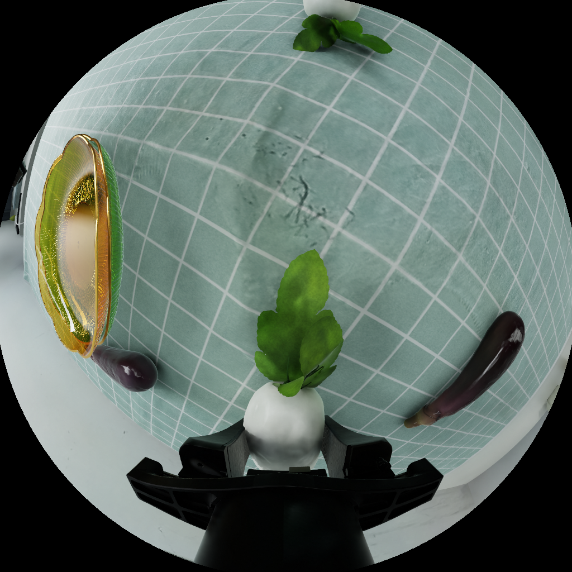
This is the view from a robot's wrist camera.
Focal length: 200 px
- How far does the camera sit from the amber yellow plate seen at (80, 303)?
A. 15.8 cm
B. 34.7 cm
- A
- More than 20 cm between the camera and the green plate seen at (114, 247)?
A. Yes
B. No
- B
- How far into the scene is the dark purple eggplant seen at (497, 344), counting from the camera?
A. 29.2 cm
B. 17.2 cm
C. 10.2 cm
D. 6.0 cm
- C
- Please report the distance between the lens and the white radish seen at (302, 347).
A. 8.0 cm
B. 13.1 cm
- A
